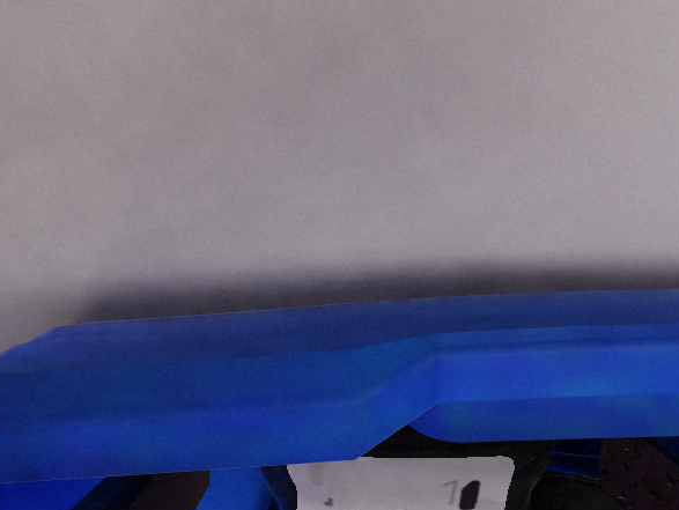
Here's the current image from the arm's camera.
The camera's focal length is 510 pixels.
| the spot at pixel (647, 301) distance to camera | 12 centimetres |
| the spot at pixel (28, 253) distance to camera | 15 centimetres |
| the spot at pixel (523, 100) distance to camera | 12 centimetres |
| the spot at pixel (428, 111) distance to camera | 13 centimetres |
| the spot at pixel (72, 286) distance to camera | 15 centimetres |
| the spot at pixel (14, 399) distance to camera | 7 centimetres |
